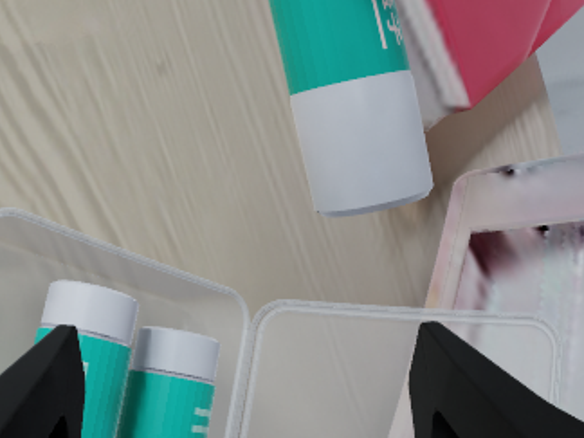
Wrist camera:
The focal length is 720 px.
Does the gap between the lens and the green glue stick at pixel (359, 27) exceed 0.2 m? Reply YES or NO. NO
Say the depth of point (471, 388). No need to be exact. 0.09 m
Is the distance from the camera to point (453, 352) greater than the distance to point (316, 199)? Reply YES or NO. NO
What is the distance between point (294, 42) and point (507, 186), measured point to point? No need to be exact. 0.22 m
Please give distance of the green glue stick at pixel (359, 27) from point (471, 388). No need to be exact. 0.07 m
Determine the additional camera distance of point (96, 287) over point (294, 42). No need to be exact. 0.04 m
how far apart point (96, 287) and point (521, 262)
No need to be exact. 0.22 m
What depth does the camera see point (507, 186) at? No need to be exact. 0.33 m
